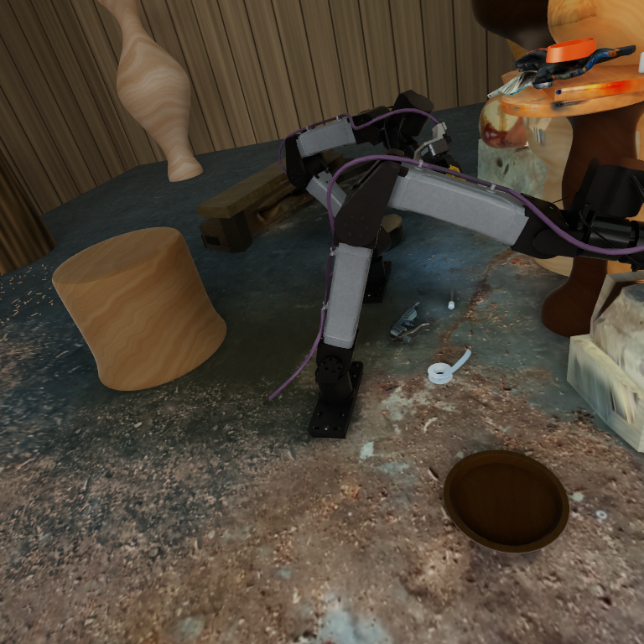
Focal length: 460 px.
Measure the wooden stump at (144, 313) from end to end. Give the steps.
True size ≈ 40.1 cm
Endpoints: (107, 239), (176, 378)
Size in the image = sqrt((176 - 107)^2 + (378 - 239)^2) = 155 px
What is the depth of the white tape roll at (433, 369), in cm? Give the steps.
True size ≈ 7.7 cm
Endpoints: (428, 378), (464, 362)
Size in the image = sqrt((464 - 428)^2 + (378 - 362)^2) = 39 px
Depth = focal length * true size / size in the image = 460 * 7.7 / 39 = 90.8 cm
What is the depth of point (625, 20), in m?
0.639
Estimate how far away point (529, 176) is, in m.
1.378
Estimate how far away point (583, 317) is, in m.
0.888
